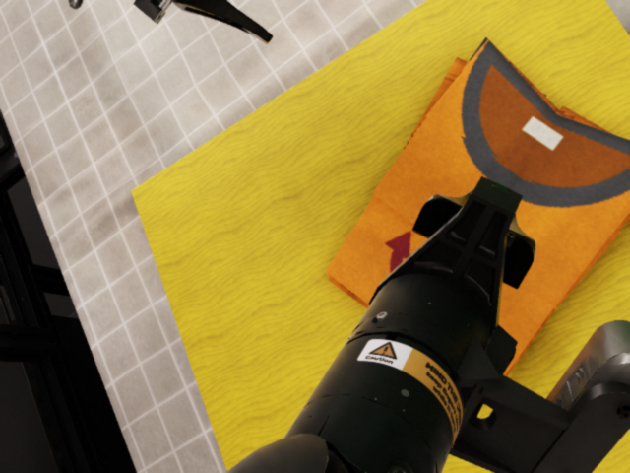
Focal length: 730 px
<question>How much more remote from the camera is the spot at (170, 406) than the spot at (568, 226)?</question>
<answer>22.1 cm.</answer>
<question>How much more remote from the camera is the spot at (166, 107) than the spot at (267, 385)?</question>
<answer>20.4 cm.</answer>
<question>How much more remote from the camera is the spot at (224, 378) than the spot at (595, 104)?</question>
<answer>8.1 cm.</answer>
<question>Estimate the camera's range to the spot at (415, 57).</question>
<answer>60.0 cm.</answer>
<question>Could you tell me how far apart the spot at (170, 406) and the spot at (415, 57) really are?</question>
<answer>41.2 cm.</answer>
